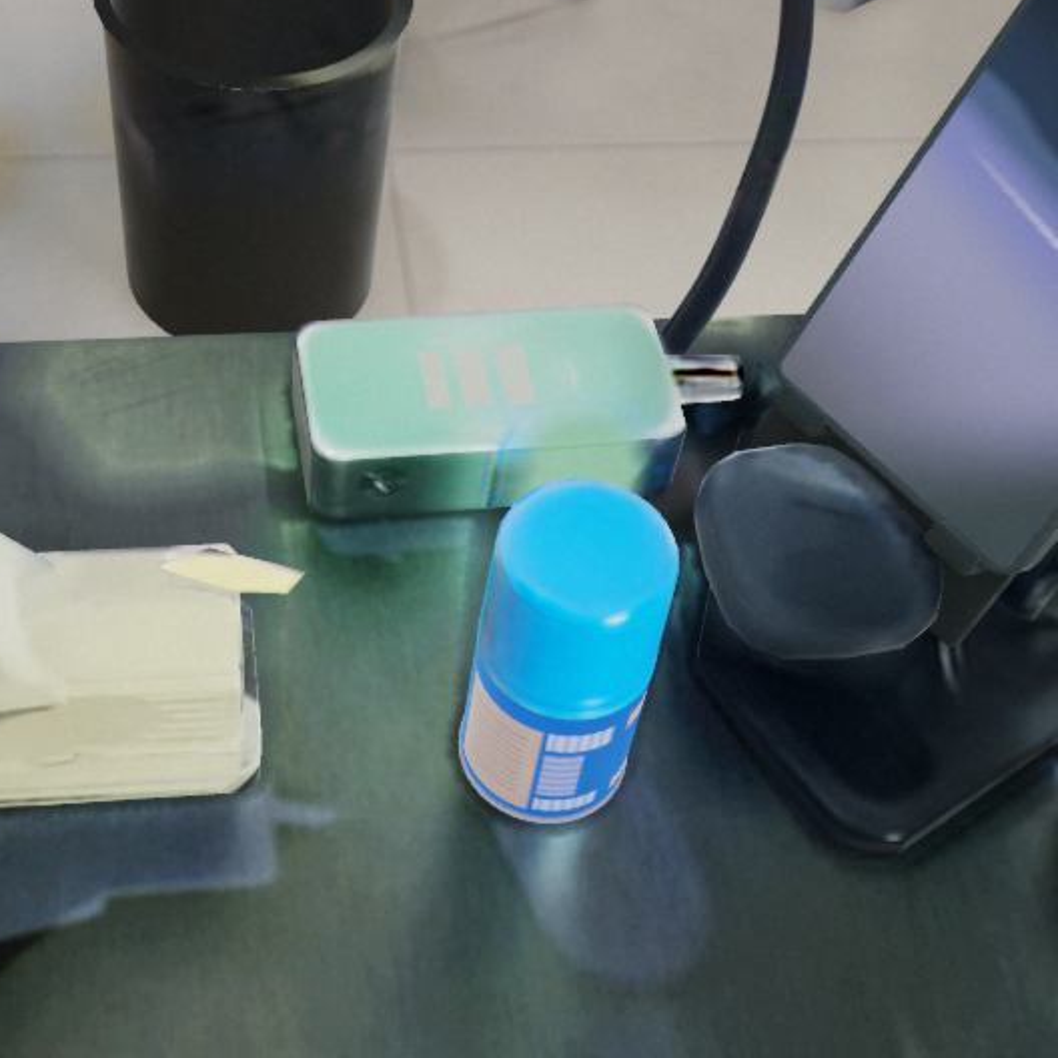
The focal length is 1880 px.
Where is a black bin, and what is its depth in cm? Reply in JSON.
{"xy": [225, 173], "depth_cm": 142.6}
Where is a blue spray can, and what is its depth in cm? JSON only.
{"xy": [499, 748], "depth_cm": 43.4}
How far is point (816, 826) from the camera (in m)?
0.451
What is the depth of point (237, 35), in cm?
159.7
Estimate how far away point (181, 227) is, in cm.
148.5
